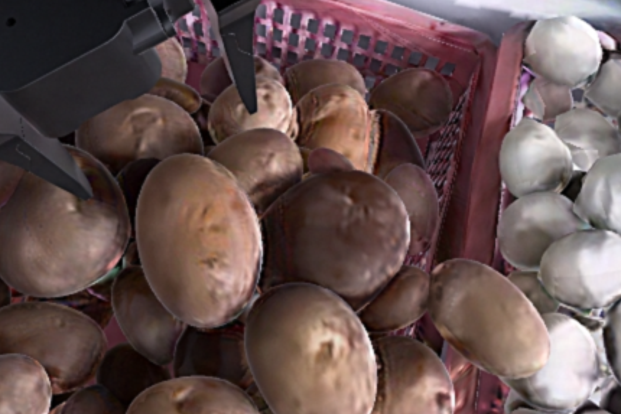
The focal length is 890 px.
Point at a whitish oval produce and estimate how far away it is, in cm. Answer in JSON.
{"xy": [572, 280], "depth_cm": 46.6}
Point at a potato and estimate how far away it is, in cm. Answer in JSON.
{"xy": [201, 234], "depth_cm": 42.4}
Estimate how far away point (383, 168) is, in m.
0.57
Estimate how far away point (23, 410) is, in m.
0.41
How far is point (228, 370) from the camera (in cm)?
44.0
